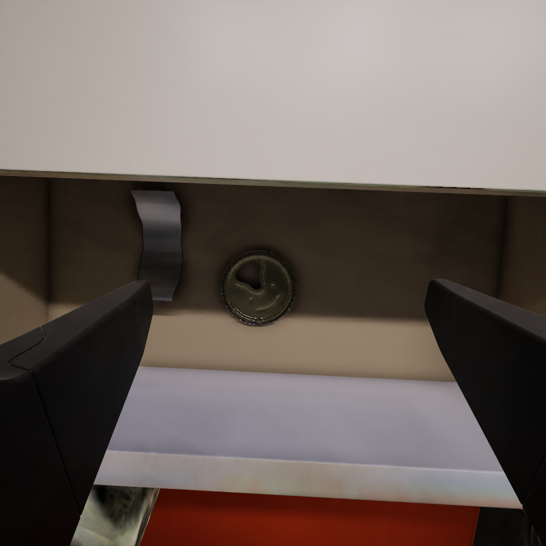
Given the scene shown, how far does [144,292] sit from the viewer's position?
0.344ft

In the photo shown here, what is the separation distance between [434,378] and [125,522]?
0.220 meters

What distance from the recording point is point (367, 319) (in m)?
0.278

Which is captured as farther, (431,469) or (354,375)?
(354,375)

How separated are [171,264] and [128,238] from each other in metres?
0.037

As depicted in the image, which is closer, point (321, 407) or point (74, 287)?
point (321, 407)

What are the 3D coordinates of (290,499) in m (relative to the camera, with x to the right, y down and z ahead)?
(0.021, 0.280, 0.475)

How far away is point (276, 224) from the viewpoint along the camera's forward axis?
0.899 ft

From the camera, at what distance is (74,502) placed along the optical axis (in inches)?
2.96

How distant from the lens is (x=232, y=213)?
0.274 metres

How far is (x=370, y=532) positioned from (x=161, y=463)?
0.421 metres

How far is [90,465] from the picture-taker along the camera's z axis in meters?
0.080

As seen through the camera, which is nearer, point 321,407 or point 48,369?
point 48,369

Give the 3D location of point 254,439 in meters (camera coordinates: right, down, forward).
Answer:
(-0.009, 0.081, 0.189)

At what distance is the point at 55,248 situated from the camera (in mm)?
280

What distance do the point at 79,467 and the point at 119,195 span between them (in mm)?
231

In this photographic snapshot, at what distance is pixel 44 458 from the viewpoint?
66 mm

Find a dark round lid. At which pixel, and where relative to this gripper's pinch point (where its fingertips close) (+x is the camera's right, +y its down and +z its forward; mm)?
(240, 299), offset (-29, 12, 160)
